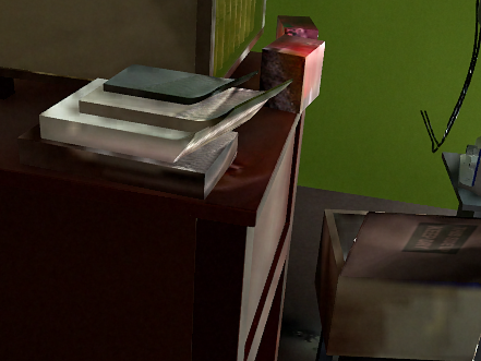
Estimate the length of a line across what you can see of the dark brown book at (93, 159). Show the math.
Physical span ≈ 19.7 cm
Opposite edges: (19, 157), (228, 165)
Span in the image = √((228 - 19)² + (165 - 157)²) = 209 px
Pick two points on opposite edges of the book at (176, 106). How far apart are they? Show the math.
Physical span ≈ 16.4 cm
Opposite edges: (79, 110), (256, 104)
Span in the image = √((256 - 79)² + (110 - 104)²) = 177 px
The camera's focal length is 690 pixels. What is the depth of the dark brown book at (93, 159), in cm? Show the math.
Depth = focal length · physical span / span in the image = 690 · 19.7 / 209 = 65.0 cm
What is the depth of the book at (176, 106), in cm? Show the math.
Depth = focal length · physical span / span in the image = 690 · 16.4 / 177 = 63.9 cm
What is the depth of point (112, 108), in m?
0.628
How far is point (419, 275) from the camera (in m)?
1.020
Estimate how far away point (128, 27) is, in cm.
70.6
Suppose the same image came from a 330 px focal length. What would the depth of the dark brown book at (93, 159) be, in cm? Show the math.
Depth = focal length · physical span / span in the image = 330 · 19.7 / 209 = 31.1 cm
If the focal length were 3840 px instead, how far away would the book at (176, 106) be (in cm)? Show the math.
Depth = focal length · physical span / span in the image = 3840 · 16.4 / 177 = 355.8 cm
